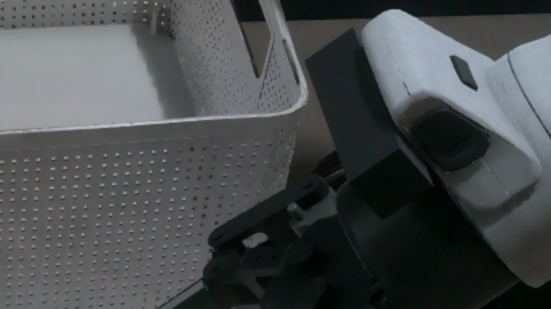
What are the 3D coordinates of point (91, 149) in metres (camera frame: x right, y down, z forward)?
(-0.083, -0.002, 1.547)

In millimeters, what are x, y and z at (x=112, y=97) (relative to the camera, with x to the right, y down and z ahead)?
(-84, -29, 1775)

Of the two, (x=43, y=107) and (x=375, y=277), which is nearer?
(x=375, y=277)

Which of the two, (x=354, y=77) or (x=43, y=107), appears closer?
(x=354, y=77)

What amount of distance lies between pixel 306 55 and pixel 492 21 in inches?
7.63

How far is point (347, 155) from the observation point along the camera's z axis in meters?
1.37

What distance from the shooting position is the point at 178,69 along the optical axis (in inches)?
70.86

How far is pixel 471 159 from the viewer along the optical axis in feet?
4.51

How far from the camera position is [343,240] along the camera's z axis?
4.754ft

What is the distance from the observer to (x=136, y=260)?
159.4 centimetres

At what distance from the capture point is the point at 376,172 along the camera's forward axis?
1.36 metres

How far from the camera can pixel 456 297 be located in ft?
4.63

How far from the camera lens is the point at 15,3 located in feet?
5.95

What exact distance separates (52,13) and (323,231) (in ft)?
1.31

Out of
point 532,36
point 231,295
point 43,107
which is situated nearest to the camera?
point 231,295

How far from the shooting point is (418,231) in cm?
139.9

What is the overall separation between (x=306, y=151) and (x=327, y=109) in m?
1.69

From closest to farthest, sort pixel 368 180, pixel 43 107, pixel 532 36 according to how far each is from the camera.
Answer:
1. pixel 368 180
2. pixel 43 107
3. pixel 532 36

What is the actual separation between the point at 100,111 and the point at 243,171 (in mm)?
208

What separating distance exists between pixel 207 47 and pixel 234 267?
0.970 ft

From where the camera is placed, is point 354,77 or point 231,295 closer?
point 354,77

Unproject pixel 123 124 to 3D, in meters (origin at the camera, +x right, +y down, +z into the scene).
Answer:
(-0.068, -0.013, 1.541)

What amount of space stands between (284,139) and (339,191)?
14.2 centimetres
